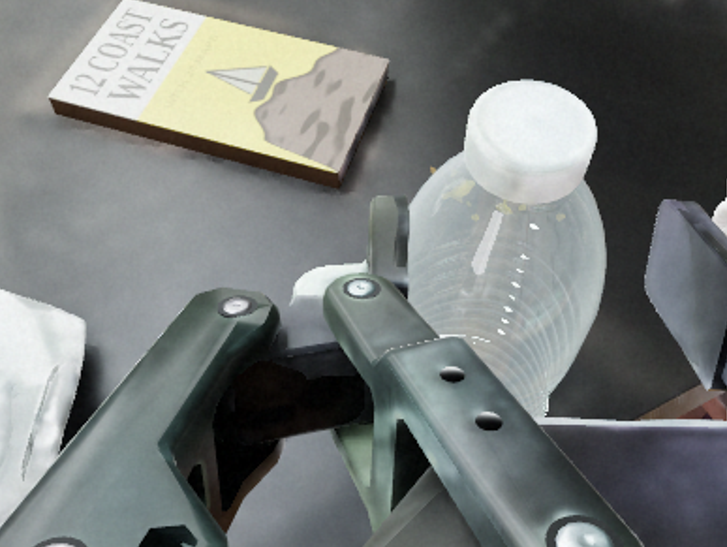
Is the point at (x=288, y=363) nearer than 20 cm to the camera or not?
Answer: yes
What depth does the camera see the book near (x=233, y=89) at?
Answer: Roughly 44.6 cm.
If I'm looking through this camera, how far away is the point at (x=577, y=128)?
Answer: Roughly 17.8 cm.
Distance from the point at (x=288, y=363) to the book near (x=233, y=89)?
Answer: They're about 35.6 cm apart.
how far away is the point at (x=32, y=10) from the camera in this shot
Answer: 50.4 cm.
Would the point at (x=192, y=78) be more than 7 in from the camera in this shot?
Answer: yes
